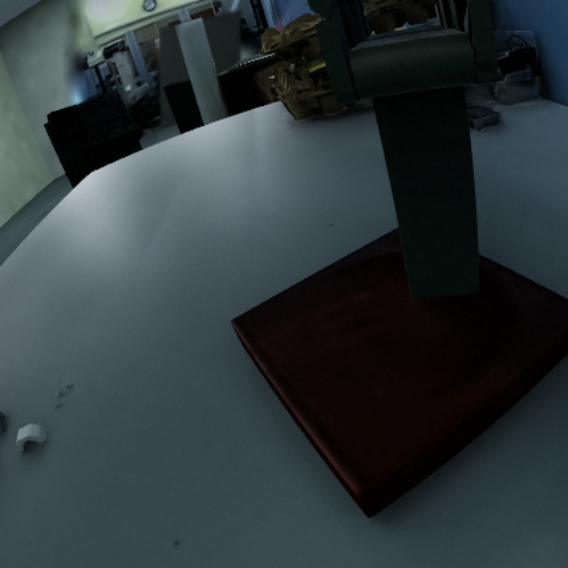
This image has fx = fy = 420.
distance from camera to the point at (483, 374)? 0.114 m
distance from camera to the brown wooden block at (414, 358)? 0.129 m
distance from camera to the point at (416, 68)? 0.069 m
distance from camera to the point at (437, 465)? 0.108 m
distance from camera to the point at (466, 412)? 0.106 m
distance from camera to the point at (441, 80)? 0.069 m
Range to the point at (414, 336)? 0.137 m
